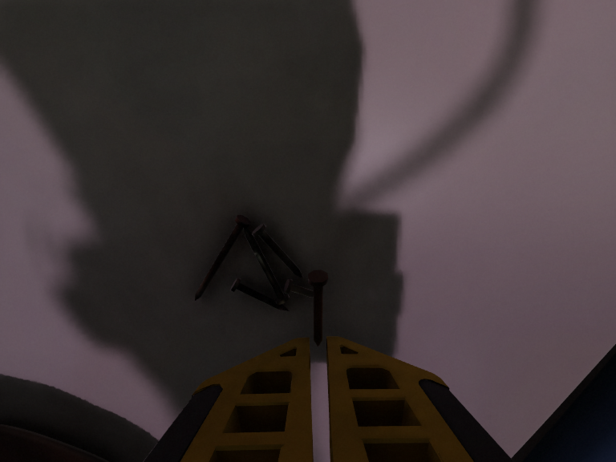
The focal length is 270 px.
Question: Tell me how far into the scene the point at <440, 73> sits, measured from the camera. Give it in cm. Return JSON.
Answer: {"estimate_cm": 8}

Question: Say how far the point at <54, 114> is from the loose nail located at <314, 276>. Give it in cm. Return JSON.
Answer: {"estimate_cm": 10}

Question: Could you check if the loose nail located at <314, 276> is closer to the camera than 10 centimeters? Return JSON.
Answer: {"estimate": true}

Question: Is the gap between the camera and the point at <272, 263> smaller than 20 centimeters? Return JSON.
Answer: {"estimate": true}

Question: From the camera, how far is the point at <2, 388> in cm? Return JSON.
Answer: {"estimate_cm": 14}

